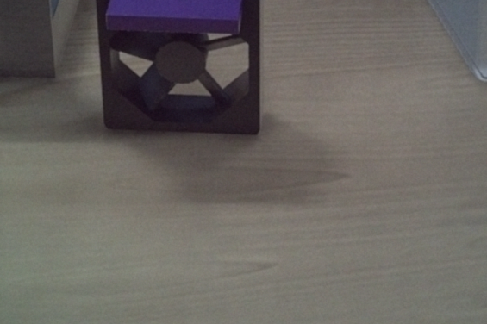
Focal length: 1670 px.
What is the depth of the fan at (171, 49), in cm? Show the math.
Physical size ≈ 5.7 cm
Opposite edges: (99, 47), (263, 53)
Size in pixels = sqrt((263 - 99)^2 + (53 - 47)^2) = 164 px
Depth = focal length * physical size / size in pixels = 1670 * 5.7 / 164 = 58.0 cm
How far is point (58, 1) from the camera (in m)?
0.624
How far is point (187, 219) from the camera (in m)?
0.556
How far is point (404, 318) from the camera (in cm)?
51.6
